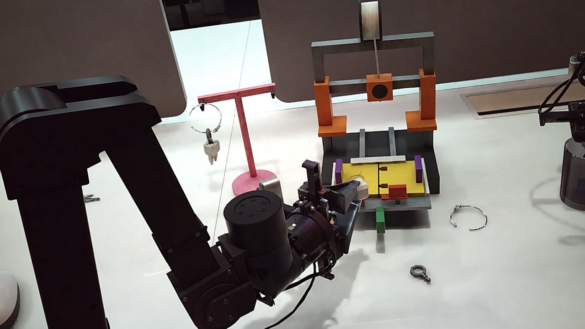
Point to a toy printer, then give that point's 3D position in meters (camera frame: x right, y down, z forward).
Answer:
(417, 127), at (0.210, -0.062, 0.909)

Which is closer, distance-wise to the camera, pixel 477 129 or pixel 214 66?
pixel 477 129

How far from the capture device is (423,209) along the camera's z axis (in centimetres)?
80.4

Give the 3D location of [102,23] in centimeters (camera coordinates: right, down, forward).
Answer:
(-39.3, -29.1, 111.9)

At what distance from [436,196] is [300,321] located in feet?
1.08

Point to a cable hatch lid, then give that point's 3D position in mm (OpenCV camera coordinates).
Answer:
[486,102], at (409, -131, 1144)

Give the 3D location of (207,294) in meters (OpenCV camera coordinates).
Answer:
(-0.085, 0.131, 0.546)

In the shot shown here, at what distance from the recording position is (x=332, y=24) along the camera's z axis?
3.692 feet

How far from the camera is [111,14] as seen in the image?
1.11 metres

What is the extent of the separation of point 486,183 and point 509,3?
1.408ft

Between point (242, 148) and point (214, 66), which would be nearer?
point (242, 148)

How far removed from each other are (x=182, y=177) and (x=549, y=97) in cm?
65.3

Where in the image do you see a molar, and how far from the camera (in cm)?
(211, 148), 91.4 cm

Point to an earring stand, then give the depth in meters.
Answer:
(243, 183), 0.984 meters

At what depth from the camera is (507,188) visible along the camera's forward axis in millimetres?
890

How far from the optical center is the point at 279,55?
1160 millimetres

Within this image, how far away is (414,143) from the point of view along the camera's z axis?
978 mm

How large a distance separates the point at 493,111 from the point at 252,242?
2.439ft

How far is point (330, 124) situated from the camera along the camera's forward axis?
37.45 inches

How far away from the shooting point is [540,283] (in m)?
0.71

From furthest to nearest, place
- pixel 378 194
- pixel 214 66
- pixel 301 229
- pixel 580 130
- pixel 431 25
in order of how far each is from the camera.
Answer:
pixel 214 66
pixel 431 25
pixel 378 194
pixel 580 130
pixel 301 229
